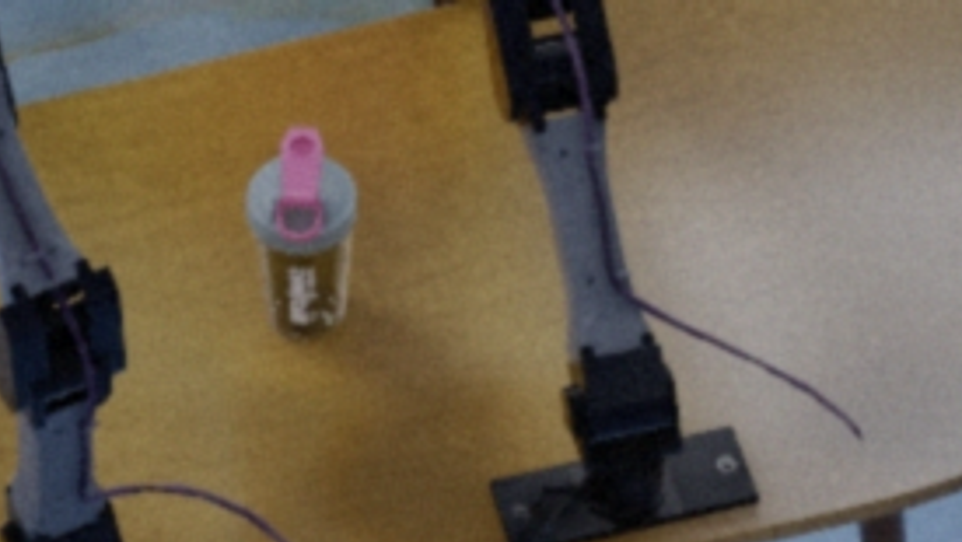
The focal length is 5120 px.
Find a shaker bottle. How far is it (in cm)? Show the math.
Position in the image: (292, 298)
Opposite edges: (263, 287), (346, 284)
Size in the image = √((346 − 263)² + (287 − 284)²) = 83 px
Real size ≈ 6.9 cm
Depth = focal length × real size ÷ size in the image = 5120 × 6.9 ÷ 83 = 425.6 cm
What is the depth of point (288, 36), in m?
4.683
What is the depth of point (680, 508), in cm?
417.9
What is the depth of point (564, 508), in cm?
414.8
